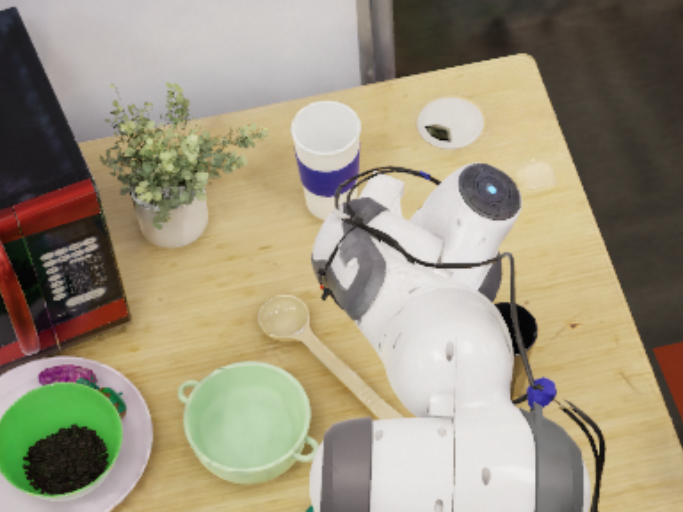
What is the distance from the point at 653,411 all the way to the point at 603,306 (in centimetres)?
16.3

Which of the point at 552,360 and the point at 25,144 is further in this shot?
the point at 552,360

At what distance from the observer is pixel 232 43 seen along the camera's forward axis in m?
2.404

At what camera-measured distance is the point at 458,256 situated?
1688mm

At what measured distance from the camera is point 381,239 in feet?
5.339

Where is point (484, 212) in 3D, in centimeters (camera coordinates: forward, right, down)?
(168.7, 14.1, -4.3)

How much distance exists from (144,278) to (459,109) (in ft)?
1.665

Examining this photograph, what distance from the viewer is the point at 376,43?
8.077 feet

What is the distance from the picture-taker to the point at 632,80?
3.495 m

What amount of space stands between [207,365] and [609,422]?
20.10 inches

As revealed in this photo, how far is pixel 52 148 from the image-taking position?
80.13 inches

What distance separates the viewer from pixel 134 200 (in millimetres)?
2237

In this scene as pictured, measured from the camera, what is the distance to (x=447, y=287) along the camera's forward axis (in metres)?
1.469

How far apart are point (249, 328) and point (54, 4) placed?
50.4 centimetres

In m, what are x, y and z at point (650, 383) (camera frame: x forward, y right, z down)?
(2.148, 0.385, 0.159)

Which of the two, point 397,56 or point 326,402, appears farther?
point 397,56

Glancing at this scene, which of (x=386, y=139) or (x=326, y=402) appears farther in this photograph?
(x=386, y=139)

